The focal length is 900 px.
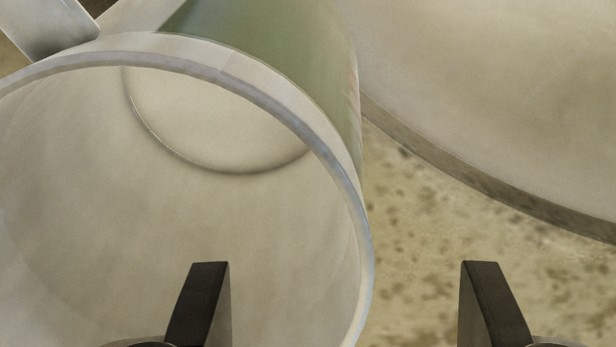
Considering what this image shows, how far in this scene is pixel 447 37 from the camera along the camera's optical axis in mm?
354

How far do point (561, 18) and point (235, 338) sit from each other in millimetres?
253

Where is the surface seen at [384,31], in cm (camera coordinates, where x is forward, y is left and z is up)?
(32.9, -2.8, 5.2)

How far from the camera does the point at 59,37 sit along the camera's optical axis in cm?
17.7

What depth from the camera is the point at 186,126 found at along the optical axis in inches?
11.10

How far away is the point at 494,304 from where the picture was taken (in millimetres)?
153

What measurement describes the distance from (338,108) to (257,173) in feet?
0.302

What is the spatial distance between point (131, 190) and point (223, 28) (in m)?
0.088

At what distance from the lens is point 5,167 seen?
206mm

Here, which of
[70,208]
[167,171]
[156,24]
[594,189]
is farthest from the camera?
[594,189]

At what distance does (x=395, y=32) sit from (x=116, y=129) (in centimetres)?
11.8

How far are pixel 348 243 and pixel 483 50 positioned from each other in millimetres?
187

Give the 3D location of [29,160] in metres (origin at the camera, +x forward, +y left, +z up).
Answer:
(0.219, 0.067, 0.003)

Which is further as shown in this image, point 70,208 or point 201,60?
point 70,208

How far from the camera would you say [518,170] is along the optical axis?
0.317 metres

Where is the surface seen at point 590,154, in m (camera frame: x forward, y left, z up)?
(0.340, -0.107, 0.007)

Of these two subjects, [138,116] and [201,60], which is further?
[138,116]

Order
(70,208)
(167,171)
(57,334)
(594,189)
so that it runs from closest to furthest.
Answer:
(57,334) → (70,208) → (167,171) → (594,189)

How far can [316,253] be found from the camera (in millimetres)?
230

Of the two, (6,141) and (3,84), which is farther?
(6,141)

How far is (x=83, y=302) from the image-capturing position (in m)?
0.223

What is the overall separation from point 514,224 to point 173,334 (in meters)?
0.179

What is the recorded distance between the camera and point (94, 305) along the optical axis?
224 mm
